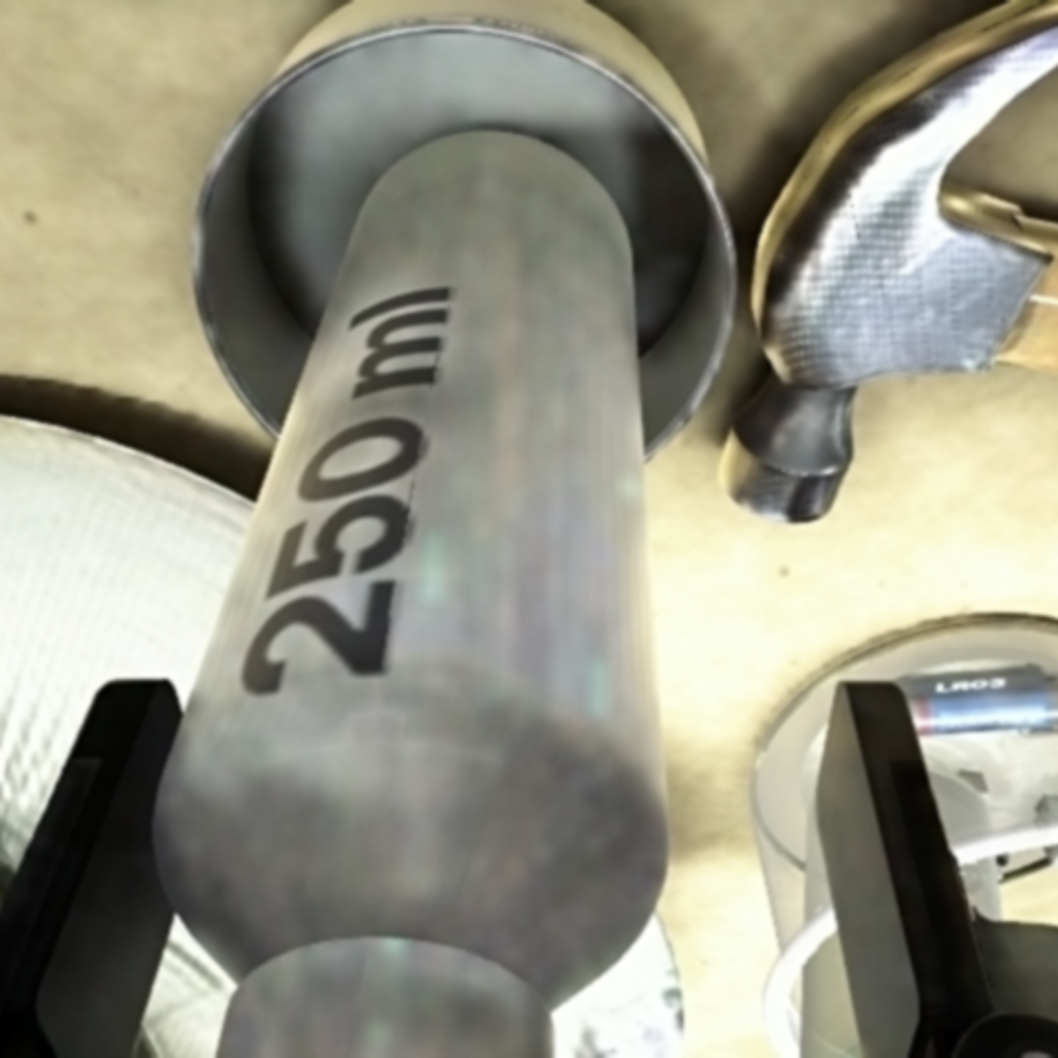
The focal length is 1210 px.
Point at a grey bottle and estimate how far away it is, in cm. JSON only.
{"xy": [461, 781], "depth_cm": 10.3}
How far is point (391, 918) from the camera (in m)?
0.10
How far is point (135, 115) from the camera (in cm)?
21.0
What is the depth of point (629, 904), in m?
0.11
